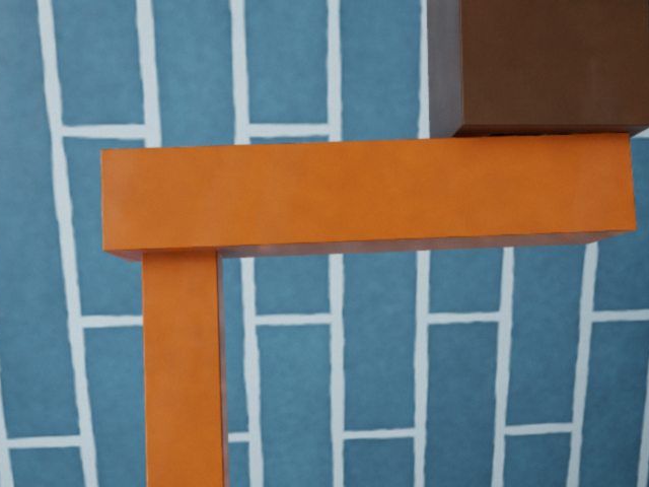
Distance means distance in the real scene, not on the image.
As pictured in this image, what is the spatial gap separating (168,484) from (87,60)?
29.0cm

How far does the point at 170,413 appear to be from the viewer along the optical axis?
136mm

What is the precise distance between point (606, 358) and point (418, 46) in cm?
19.3

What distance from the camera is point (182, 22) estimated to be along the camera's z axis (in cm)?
38.6

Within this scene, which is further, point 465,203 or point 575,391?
point 575,391

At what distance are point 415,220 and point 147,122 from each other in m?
0.28

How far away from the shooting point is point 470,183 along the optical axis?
13.7 cm

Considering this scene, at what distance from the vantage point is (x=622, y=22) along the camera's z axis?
136mm

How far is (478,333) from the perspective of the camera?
0.45 metres

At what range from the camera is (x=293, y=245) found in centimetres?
13.6

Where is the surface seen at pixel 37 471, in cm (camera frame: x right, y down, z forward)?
(-14.5, 11.5, 44.3)

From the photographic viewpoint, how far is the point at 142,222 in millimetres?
134

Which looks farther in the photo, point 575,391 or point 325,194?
point 575,391

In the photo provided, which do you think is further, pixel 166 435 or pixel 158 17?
pixel 158 17

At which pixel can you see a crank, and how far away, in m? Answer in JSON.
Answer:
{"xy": [367, 192], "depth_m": 0.136}

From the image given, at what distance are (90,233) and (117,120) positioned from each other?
0.06 meters

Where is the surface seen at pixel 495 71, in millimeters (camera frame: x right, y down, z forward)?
(26, -26, 134)

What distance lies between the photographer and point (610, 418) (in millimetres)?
471
